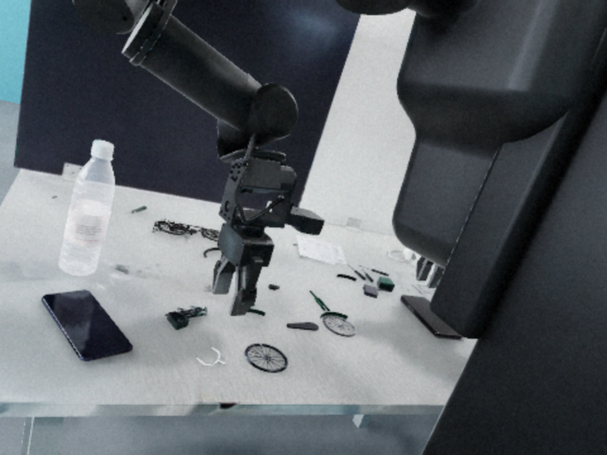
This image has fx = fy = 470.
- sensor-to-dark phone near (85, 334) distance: 613 mm.
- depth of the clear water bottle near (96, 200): 709 mm.
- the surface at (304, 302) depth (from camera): 934 mm.
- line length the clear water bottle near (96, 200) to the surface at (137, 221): 353 mm.
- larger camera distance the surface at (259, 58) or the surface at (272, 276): The surface at (259, 58).
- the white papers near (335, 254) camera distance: 1260 mm.
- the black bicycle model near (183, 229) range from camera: 1053 mm.
